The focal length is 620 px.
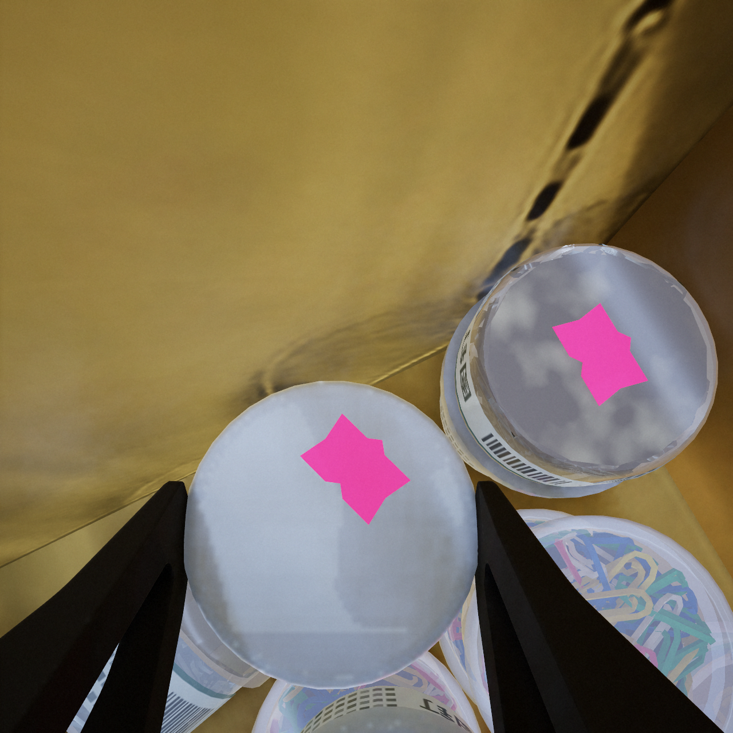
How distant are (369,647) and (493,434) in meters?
0.050

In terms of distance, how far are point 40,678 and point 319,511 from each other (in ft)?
0.184

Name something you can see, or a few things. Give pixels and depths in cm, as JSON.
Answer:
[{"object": "small tub", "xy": [634, 384], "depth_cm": 12.8}, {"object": "white-lidded tub", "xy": [343, 454], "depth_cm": 12.2}]

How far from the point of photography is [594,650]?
2.99 inches

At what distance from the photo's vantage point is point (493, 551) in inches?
4.09

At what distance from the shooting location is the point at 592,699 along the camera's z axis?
6.9 cm

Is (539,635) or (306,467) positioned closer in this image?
(539,635)

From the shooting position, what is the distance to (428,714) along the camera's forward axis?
0.409 feet

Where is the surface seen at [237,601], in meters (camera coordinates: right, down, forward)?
(-0.024, 0.044, 0.116)

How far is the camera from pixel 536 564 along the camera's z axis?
0.092m

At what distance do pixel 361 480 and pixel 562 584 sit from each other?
0.044 meters

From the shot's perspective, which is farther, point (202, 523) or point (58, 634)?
point (202, 523)

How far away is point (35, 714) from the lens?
6.9cm

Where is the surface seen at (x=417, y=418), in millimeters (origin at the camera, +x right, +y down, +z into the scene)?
(10, 10, 124)

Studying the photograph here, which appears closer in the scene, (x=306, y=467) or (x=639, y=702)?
(x=639, y=702)

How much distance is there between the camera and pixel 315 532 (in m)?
0.119

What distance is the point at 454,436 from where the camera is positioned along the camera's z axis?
160 mm
